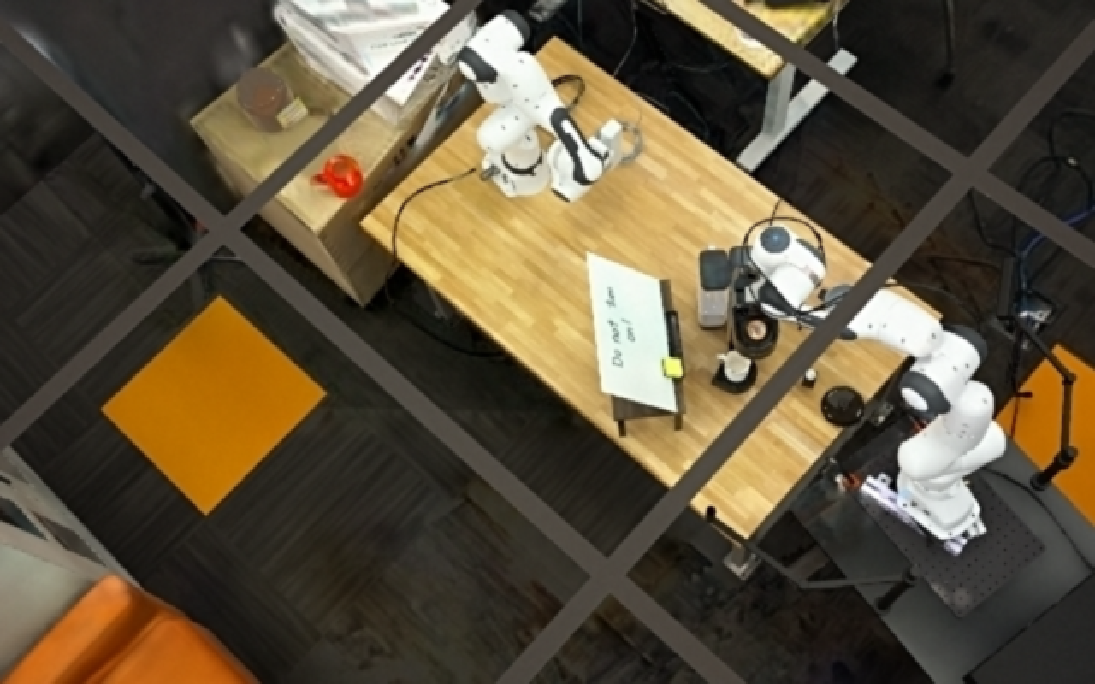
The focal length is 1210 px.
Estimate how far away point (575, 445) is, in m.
4.244
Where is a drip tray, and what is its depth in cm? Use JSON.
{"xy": [745, 385], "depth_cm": 345.9}
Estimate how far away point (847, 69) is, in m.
4.650
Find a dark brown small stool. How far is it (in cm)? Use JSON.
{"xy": [639, 409], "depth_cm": 328.8}
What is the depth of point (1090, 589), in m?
3.038
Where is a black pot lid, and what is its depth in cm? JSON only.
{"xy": [849, 411], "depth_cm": 341.4}
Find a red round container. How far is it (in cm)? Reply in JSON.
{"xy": [344, 168], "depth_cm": 378.8}
